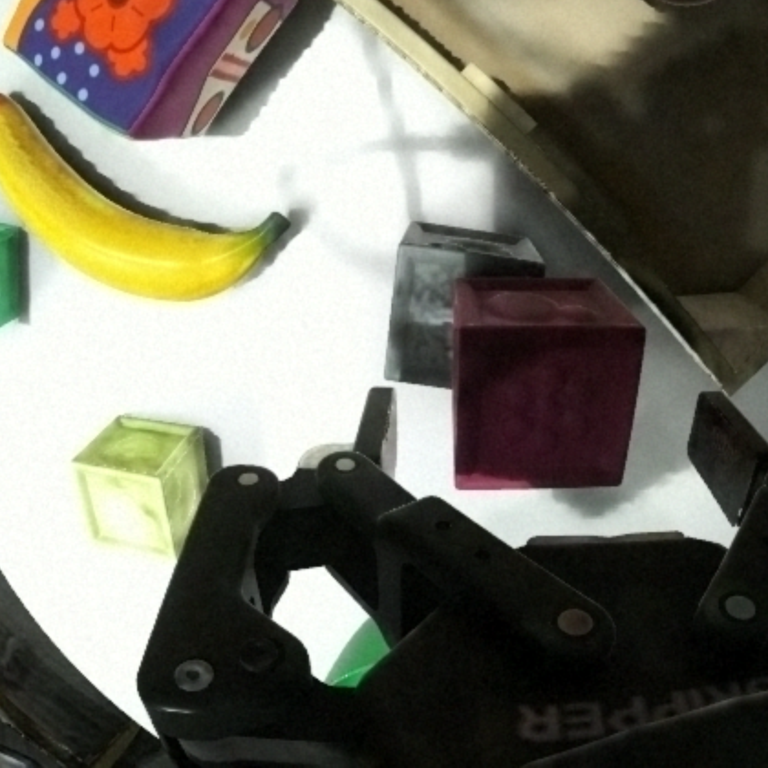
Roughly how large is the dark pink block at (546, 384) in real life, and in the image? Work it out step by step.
Real size ≈ 5.5 cm
Edges: (452, 384), (639, 384)
Size in pixels = 639 − 452 = 187 px
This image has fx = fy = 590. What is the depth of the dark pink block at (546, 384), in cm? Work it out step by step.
Depth = focal length × real size ÷ size in pixels = 590 × 5.5 ÷ 187 = 17.4 cm
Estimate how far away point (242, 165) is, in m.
0.256
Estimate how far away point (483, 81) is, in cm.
18.9
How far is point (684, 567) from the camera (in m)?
0.085
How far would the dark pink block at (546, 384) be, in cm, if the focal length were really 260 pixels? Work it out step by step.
Depth = focal length × real size ÷ size in pixels = 260 × 5.5 ÷ 187 = 7.6 cm
